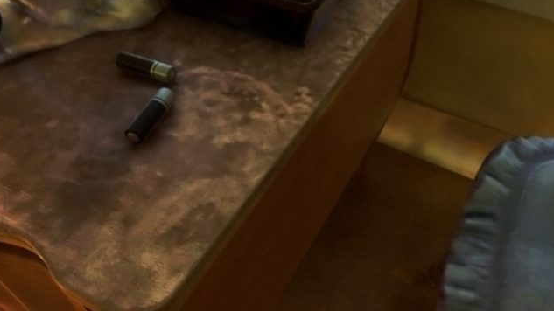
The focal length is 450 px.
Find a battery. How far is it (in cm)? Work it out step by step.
Position in the image: (146, 69)
Opposite edges: (115, 58), (175, 76)
Span in the image = √((175 - 115)² + (76 - 58)²) = 63 px
Physical span ≈ 5.1 cm
Distance from the camera = focal length · physical span / span in the image = 450 · 5.1 / 63 = 36.4 cm
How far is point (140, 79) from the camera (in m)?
0.37
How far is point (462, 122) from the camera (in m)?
0.98
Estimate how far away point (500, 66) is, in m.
0.87
